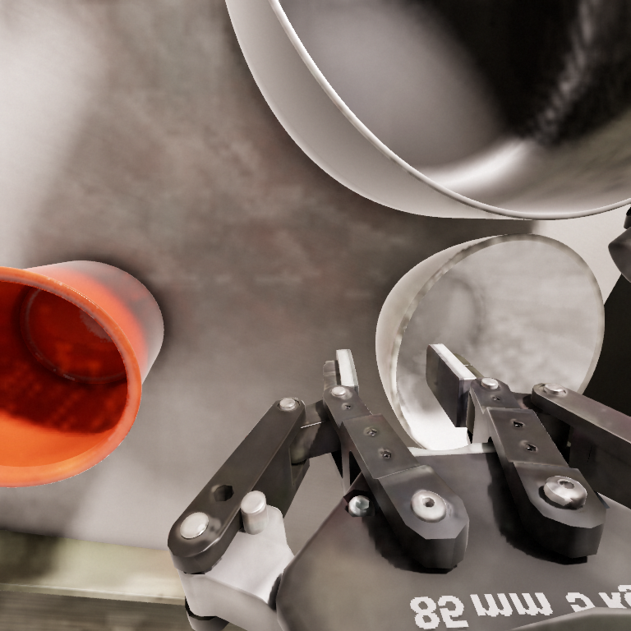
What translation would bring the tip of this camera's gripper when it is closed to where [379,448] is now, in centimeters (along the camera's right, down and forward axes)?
(-2.0, 0.9, -8.2)

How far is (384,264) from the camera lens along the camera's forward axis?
0.767 feet

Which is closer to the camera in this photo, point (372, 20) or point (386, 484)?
point (386, 484)

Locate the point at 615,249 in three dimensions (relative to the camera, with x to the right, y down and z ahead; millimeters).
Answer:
(140, -31, 157)

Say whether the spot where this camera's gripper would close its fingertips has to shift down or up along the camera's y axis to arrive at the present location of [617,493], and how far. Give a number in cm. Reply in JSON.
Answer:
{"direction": "down", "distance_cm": 2.5}

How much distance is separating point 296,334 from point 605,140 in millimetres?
214

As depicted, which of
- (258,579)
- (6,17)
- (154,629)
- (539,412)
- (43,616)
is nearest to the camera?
(258,579)

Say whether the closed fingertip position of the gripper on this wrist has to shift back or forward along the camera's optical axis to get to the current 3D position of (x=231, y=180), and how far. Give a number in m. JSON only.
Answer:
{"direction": "forward", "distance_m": 0.032}

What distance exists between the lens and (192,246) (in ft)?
0.670

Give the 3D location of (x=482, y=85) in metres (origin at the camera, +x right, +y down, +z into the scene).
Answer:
(0.105, -0.145, 0.213)

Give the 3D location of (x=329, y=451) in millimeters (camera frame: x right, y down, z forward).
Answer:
(5, 47, 118)

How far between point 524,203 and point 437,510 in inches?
7.09

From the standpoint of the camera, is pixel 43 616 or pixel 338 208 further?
pixel 43 616

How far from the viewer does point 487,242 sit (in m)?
0.161

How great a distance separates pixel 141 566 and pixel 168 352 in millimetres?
156

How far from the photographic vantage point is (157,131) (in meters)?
0.185

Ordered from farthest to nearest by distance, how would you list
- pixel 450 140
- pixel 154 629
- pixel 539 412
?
pixel 154 629, pixel 450 140, pixel 539 412

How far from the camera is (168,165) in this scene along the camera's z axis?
19.1 cm

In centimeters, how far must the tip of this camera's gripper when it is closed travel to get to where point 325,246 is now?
9.3

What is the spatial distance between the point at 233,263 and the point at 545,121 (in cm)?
22.4

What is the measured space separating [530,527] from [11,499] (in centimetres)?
29.7

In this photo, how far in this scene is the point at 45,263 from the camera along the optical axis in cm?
19.0

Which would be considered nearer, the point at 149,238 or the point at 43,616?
the point at 149,238

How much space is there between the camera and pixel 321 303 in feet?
0.759

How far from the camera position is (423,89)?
0.206 m

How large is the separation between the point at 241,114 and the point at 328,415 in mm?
173

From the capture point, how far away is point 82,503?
0.232 metres
